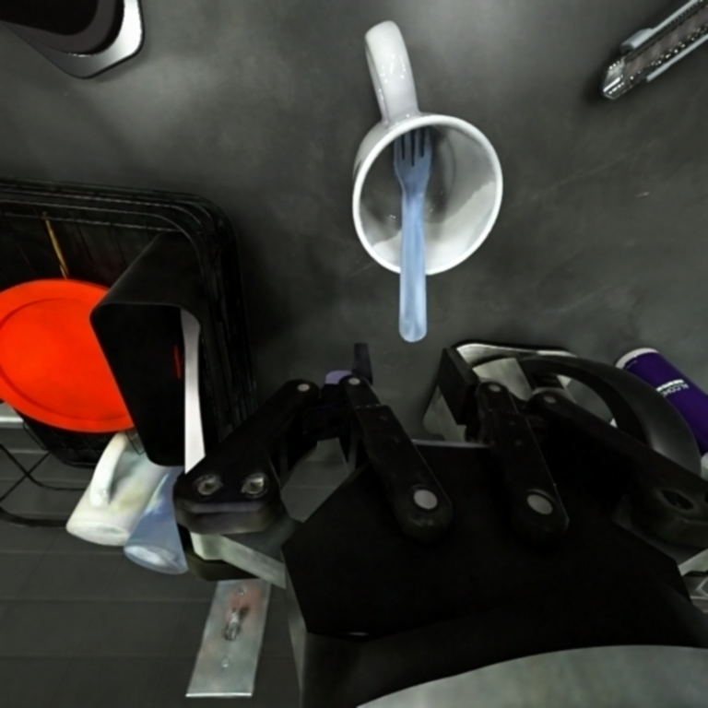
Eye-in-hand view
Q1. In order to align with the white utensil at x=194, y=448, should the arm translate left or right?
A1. That's left.

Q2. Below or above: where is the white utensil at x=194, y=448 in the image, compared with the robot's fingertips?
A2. In the image, the white utensil at x=194, y=448 is below the robot's fingertips.

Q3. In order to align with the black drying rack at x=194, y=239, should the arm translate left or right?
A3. That's left.

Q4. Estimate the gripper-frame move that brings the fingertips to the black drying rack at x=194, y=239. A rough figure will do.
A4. The TCP reaches the black drying rack at x=194, y=239 after a tool-frame translation of 11 cm to the left, 6 cm up and 4 cm forward.

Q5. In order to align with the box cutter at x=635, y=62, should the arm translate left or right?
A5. That's right.

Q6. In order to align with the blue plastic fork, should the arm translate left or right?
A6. That's right.

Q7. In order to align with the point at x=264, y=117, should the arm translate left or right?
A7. That's left.

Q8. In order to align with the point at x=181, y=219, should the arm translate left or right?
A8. That's left.

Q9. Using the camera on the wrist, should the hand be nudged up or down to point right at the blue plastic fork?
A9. Go up to aim at the blue plastic fork.

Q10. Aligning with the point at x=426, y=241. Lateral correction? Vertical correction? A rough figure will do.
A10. Move the gripper 3 cm to the right and 5 cm up.

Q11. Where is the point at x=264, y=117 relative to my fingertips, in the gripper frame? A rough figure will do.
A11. The fingertips will meet the point at x=264, y=117 after a gripper-frame move of 9 cm to the left, 13 cm up and 15 cm forward.

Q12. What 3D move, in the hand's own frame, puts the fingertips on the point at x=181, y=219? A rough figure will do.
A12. The TCP reaches the point at x=181, y=219 after a tool-frame translation of 12 cm to the left, 7 cm up and 5 cm forward.

